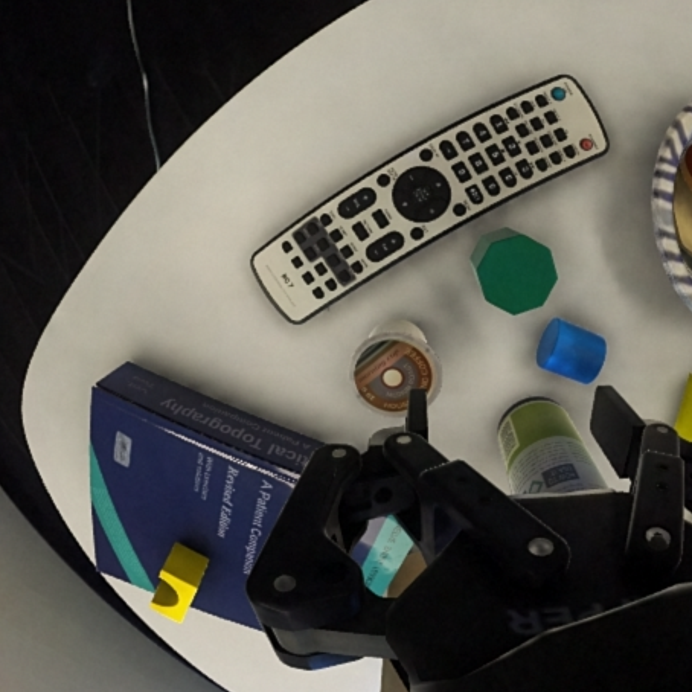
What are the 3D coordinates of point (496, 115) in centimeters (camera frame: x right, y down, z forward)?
(6.8, -11.9, 18.6)

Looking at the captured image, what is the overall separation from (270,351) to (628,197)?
0.241 meters

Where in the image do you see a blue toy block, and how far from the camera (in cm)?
(586,346), 21.0 cm

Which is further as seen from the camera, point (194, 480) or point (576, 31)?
point (194, 480)

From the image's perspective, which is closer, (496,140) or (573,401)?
(496,140)

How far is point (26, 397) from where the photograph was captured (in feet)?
1.112

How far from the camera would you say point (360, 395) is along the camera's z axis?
0.223 m

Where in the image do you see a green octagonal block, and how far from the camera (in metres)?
[520,279], 0.193 metres

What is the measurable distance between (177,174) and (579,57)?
0.820 feet

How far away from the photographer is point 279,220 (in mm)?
248

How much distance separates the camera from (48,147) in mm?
1039

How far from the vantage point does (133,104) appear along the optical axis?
0.962m

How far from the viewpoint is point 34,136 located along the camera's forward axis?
1.035 m

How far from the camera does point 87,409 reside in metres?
0.325

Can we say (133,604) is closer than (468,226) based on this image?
No

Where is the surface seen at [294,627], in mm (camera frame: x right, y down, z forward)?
(-12, 53, 69)

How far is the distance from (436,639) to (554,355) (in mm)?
189

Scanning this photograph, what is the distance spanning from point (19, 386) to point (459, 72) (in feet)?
5.929

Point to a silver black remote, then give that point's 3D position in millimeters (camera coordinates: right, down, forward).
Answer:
(416, 180), at (33, -84, 205)

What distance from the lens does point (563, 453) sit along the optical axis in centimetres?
18.8
